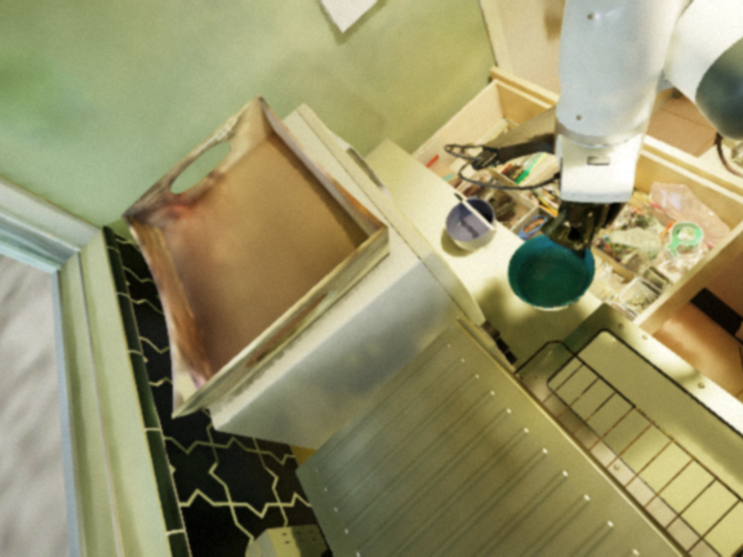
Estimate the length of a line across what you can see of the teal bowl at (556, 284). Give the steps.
Real size ≈ 11.5 cm
Edges: (509, 261), (589, 286)
Apparent size = √((589 − 509)² + (286 − 261)²) = 84 px
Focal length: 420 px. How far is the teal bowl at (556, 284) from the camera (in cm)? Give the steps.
Depth = focal length × real size ÷ apparent size = 420 × 11.5 ÷ 84 = 57.5 cm
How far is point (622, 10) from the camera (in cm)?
30.8
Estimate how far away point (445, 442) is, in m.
0.497
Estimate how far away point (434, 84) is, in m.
1.172
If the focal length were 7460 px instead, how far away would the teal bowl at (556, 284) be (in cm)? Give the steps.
Depth = focal length × real size ÷ apparent size = 7460 × 11.5 ÷ 84 = 1021.3 cm
